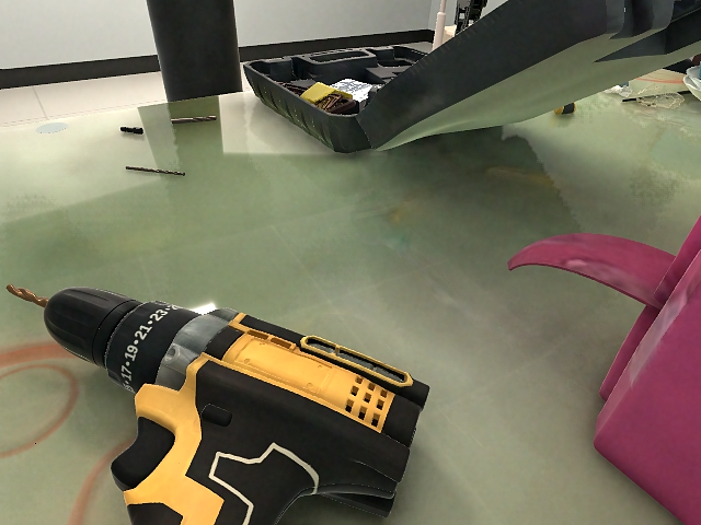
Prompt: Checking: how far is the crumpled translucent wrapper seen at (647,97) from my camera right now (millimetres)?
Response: 669mm

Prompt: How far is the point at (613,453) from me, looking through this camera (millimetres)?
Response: 211mm

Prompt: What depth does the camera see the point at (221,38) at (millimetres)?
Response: 684mm

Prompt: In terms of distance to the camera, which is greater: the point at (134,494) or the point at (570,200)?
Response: the point at (570,200)

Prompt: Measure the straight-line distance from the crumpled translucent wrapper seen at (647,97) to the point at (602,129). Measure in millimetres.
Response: 158mm

